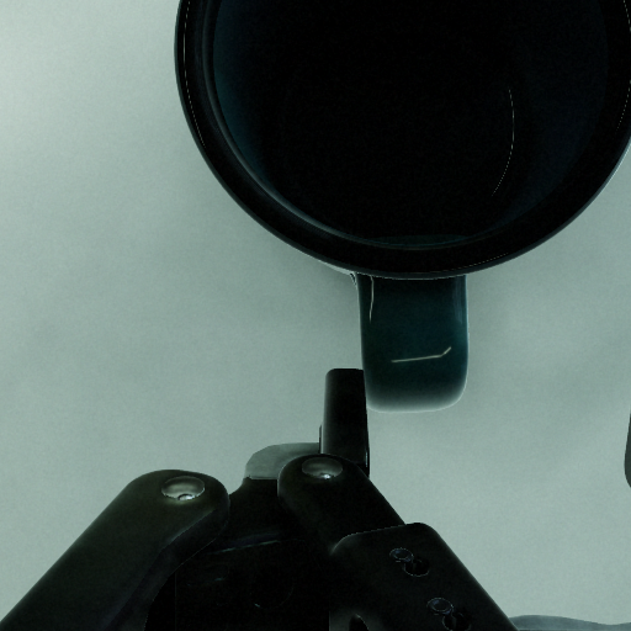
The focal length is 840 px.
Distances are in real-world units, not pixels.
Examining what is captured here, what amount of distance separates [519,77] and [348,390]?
149 millimetres

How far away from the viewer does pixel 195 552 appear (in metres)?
0.107

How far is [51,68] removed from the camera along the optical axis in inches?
11.06

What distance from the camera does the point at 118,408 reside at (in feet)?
0.903

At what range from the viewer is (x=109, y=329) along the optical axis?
27.6cm

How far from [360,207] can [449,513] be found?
10.1 centimetres

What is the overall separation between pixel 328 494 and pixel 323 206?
0.530ft

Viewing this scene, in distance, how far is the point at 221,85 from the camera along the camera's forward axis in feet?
0.633

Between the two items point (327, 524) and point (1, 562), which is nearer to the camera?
point (327, 524)

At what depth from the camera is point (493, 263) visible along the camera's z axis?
17.8cm

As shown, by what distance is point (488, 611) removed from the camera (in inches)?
3.26

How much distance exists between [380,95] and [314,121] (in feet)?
0.073

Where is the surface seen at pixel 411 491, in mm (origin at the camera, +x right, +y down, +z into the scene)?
(30, 56, 269)

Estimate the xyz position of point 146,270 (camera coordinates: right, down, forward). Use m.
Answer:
(-0.055, -0.015, 0.277)

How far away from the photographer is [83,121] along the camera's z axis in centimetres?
28.0

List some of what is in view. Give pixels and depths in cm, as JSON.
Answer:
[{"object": "dark teal mug", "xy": [464, 59], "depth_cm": 26.2}]

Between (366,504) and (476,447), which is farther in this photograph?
(476,447)

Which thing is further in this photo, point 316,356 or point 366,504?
point 316,356
